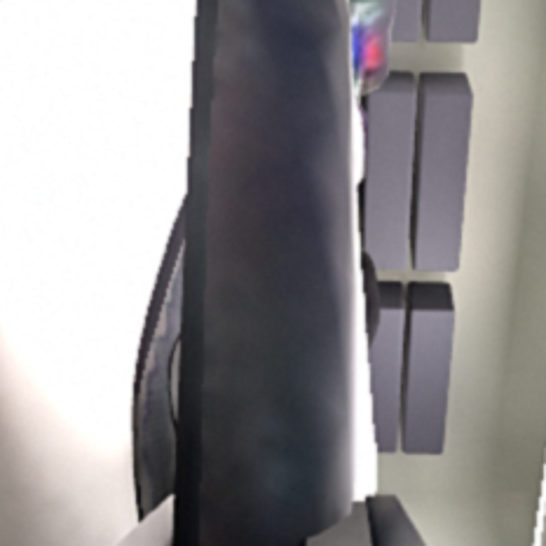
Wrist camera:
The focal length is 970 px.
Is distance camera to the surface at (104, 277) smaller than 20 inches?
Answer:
Yes
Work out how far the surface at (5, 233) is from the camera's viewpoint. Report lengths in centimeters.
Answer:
23.1 centimeters.
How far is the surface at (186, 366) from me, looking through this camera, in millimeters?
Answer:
About 112 millimeters.
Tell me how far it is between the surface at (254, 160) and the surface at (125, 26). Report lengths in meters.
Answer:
Straight line: 0.228 meters.
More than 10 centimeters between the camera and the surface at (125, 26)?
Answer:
Yes
